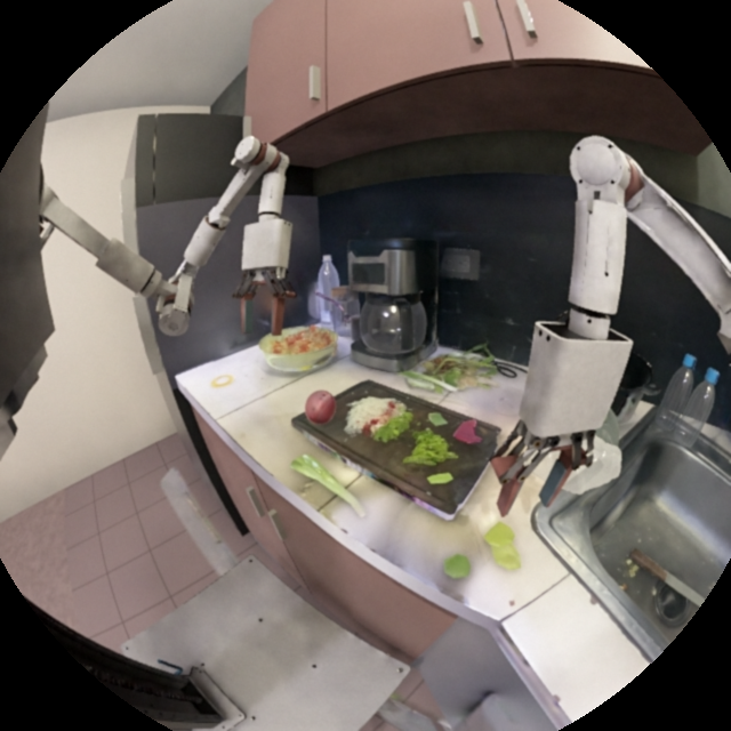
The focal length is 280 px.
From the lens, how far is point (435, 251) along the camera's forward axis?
65.4cm

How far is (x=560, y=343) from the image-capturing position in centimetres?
15.7

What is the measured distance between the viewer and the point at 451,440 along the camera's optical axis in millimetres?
427

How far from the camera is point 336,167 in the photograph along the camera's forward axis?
0.844 meters

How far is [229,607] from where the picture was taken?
50.4 cm

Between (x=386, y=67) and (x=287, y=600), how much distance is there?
48.09 inches

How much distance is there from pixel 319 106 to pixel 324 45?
0.194 m

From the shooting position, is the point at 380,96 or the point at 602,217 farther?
the point at 380,96

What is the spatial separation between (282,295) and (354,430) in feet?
0.806

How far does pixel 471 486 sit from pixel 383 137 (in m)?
0.845

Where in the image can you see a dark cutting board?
[456, 493]

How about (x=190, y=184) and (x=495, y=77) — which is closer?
(x=495, y=77)

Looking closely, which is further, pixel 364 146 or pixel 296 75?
pixel 364 146

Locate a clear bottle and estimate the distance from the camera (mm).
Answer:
[680,432], 321 mm

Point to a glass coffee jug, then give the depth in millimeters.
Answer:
(395,336), 655 millimeters

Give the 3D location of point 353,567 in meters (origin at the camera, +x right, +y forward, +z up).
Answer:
(-0.018, 0.344, -0.295)

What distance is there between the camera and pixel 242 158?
1.139 feet

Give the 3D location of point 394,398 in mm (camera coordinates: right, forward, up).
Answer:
(57, 552, -64)

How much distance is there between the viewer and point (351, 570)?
35.8 cm

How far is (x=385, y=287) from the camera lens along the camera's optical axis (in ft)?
2.004
